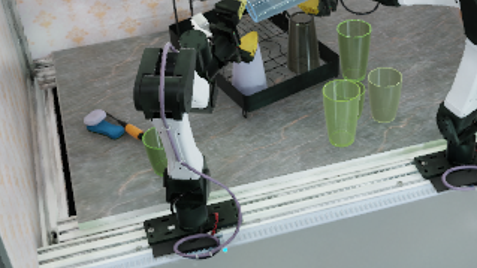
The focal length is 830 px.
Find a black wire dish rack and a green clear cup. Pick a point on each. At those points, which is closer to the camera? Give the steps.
Black wire dish rack: at (175, 29), depth ≈ 221.8 cm
Green clear cup: at (340, 119), depth ≈ 184.6 cm
Depths: 184.6 < 221.8
Closer: green clear cup
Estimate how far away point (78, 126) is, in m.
2.00
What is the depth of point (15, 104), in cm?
190.2
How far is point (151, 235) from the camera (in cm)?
169.7
